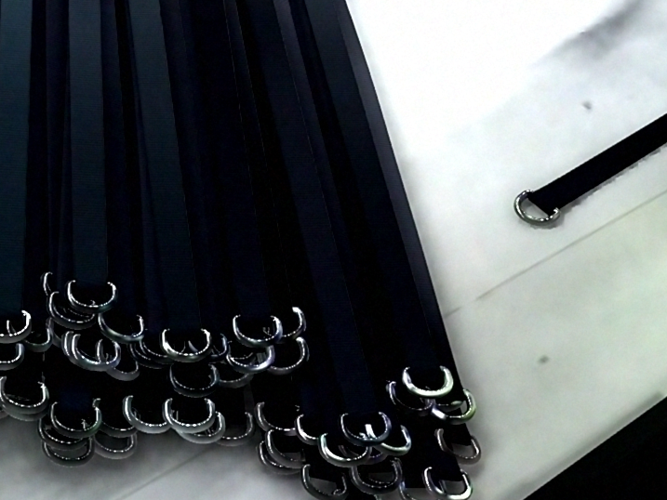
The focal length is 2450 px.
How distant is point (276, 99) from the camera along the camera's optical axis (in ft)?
4.30

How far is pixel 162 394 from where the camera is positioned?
1.16 meters

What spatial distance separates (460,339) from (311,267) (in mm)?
86

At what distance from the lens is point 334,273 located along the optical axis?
48.00 inches

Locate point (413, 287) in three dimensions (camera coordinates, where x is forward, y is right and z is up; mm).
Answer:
(1227, 40, -19)

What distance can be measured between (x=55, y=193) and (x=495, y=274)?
0.775 feet

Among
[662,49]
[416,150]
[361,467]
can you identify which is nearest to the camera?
[361,467]

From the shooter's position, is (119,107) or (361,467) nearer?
(361,467)

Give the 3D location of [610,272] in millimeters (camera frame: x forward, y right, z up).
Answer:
(1292, 146, -12)

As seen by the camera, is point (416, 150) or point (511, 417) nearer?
point (511, 417)

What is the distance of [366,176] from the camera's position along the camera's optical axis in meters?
1.28

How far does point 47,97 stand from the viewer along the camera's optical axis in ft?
4.12

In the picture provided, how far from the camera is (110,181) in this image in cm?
121.4

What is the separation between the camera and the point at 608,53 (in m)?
1.43

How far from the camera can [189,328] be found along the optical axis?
1.15m

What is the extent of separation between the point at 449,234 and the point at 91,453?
0.26 metres

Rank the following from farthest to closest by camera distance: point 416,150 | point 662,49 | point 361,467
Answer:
point 662,49 → point 416,150 → point 361,467

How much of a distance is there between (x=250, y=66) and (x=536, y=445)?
0.939ft

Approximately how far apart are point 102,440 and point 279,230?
0.527 feet

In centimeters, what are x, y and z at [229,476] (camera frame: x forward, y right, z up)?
(115.1, -4.9, -10.6)

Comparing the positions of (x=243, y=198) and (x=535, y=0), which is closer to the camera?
(x=243, y=198)

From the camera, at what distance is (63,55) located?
128.6cm

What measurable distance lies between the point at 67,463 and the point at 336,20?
36.3cm
